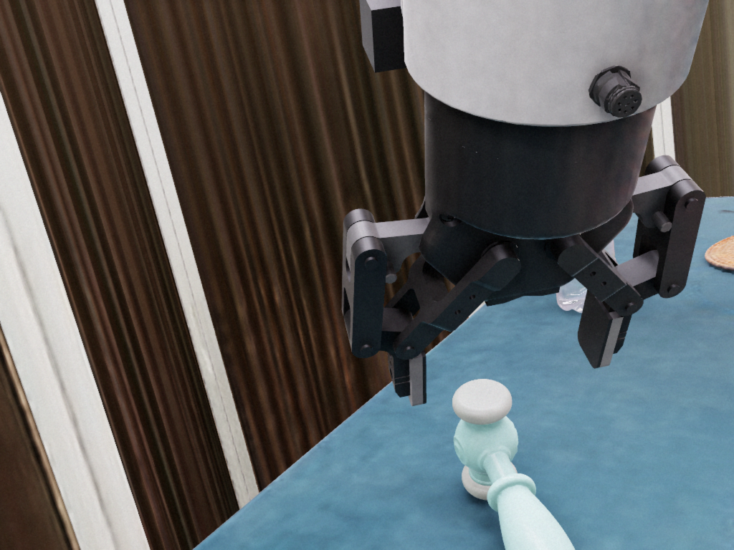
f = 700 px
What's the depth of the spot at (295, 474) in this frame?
0.499 meters.
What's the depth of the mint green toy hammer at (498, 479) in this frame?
0.377 meters.
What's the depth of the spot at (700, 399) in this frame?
0.487 meters.
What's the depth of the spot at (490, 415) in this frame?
0.388 meters.
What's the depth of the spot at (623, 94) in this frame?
0.174 meters.
